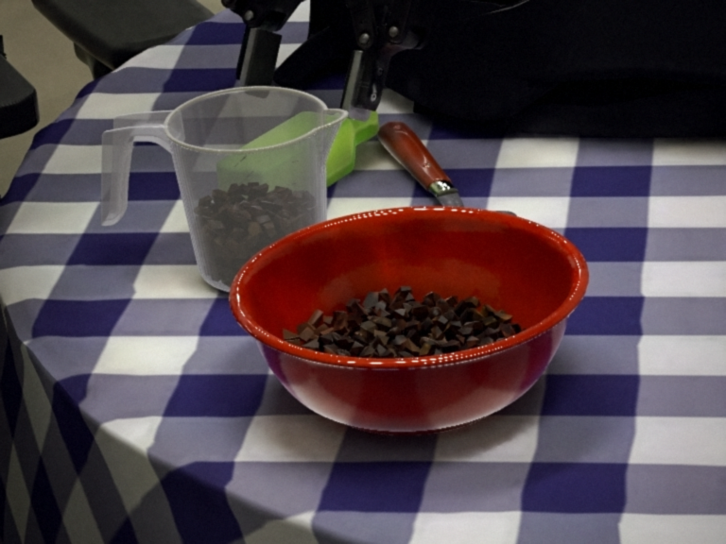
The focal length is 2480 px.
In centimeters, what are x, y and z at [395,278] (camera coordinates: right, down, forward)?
(1.6, 0.3, 120.2)

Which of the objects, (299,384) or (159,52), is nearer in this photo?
(299,384)

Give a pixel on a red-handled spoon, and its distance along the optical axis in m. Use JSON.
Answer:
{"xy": [399, 144], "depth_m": 1.391}

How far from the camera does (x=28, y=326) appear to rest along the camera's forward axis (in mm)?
1246

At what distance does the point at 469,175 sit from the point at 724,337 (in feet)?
0.792

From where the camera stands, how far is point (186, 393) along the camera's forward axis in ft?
3.829

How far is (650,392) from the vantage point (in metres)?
1.134

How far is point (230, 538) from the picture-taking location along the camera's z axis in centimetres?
109.2

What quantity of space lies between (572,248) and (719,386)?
9.3cm

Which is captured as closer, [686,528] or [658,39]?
[686,528]

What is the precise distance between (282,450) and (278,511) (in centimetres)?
5.0

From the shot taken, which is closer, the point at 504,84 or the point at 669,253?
the point at 669,253

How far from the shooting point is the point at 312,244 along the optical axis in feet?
3.890

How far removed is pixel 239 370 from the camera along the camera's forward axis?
3.884 ft

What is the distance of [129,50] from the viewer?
6.055 ft

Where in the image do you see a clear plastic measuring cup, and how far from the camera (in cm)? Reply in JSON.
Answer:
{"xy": [224, 136], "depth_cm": 128.5}

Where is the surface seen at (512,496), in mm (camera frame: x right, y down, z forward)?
(64, 96, 1061)

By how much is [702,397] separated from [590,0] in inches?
13.05

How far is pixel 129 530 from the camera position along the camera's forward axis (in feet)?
3.799
